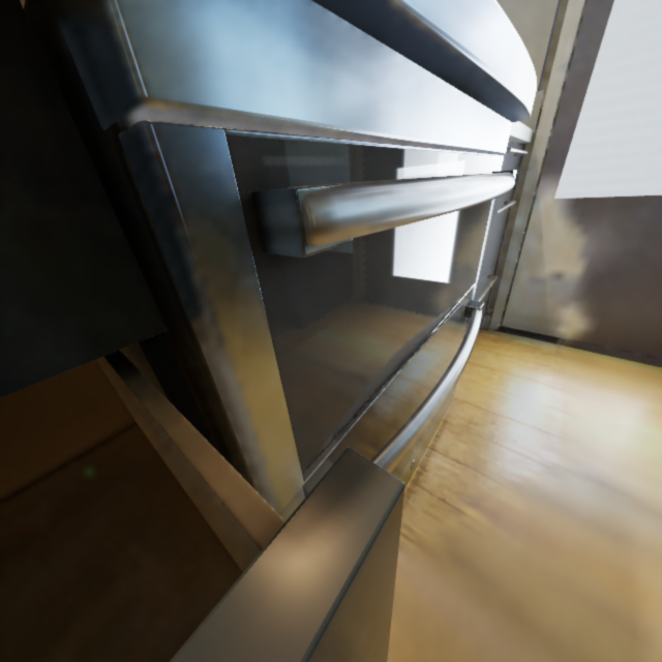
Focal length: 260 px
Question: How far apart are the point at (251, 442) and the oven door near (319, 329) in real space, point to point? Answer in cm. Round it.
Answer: 10 centimetres.

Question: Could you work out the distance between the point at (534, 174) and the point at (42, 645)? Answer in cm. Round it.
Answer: 171 centimetres.

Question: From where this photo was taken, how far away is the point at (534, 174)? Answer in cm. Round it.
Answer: 109 centimetres.

